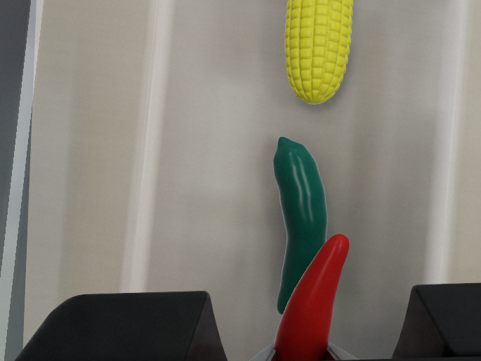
With respect to the gripper tips, the lateral displacement of the yellow toy corn at (326,7) is 0.5 inches right.
Only counting the approach direction, the yellow toy corn at (326,7) is forward of the fingertip plane by 2.5 inches.
In the gripper frame, the vertical correction needed to align with the yellow toy corn at (326,7) is 4.9 inches up.
